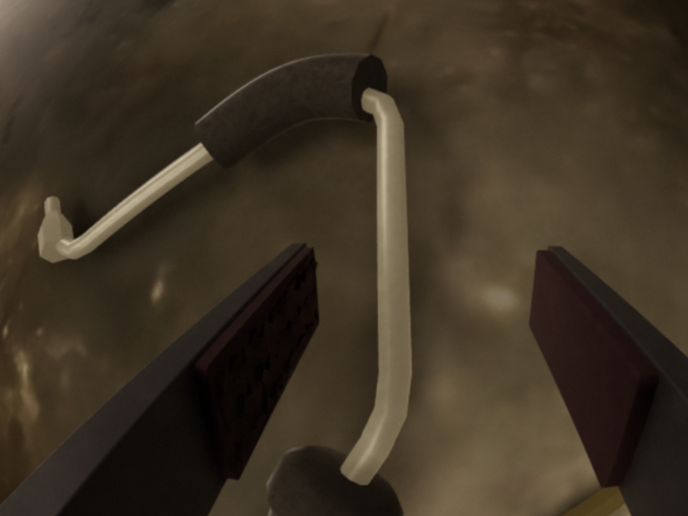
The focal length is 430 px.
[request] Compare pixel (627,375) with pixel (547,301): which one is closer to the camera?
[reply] pixel (627,375)
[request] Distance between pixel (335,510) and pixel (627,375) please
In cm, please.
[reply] 6.8
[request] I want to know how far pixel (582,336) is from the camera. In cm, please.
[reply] 5.9
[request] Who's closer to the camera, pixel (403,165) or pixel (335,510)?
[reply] pixel (335,510)
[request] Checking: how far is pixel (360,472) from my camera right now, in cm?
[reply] 9.5
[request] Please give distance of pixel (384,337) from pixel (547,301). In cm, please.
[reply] 4.0
